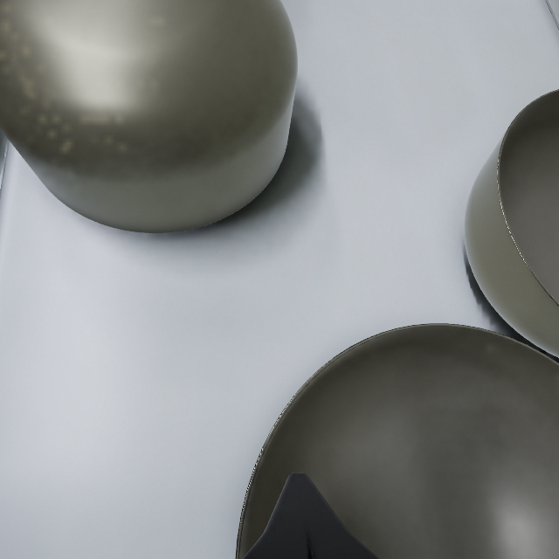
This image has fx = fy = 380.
What is the distance that the fingertips are from the spot at pixel (37, 71)?
Answer: 14.8 cm.
Check whether the spot at pixel (203, 183) sits less than 6.4 cm away from the jaw tips. (Y/N)
Answer: N.
Estimate the distance from the camera to the spot at pixel (368, 383).
Answer: 14.0 cm.
What's the planar correction from the current tool axis to the spot at pixel (368, 383)?
Answer: 2.8 cm to the right and 1.1 cm up.
